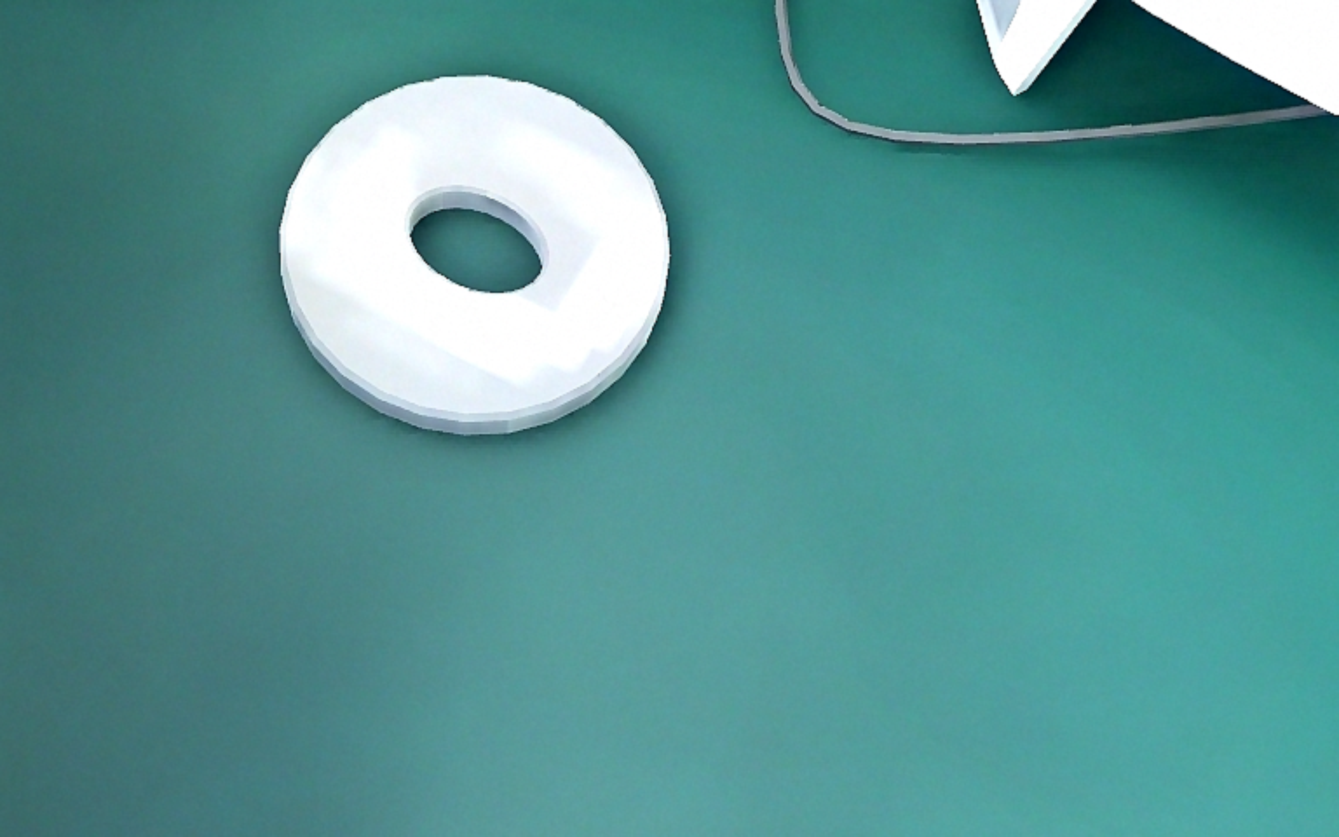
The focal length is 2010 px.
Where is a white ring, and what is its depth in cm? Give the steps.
Pixel: (513, 372)
Opposite edges: (280, 262), (669, 248)
Apparent size = sqrt((669 - 280)^2 + (262 - 248)^2) = 389 px
Real size ≈ 4.3 cm
Distance from the camera = focal length * real size / apparent size = 2010 * 4.3 / 389 = 22.2 cm
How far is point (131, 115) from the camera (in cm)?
22.8
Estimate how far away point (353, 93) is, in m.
0.232
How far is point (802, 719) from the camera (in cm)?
20.9
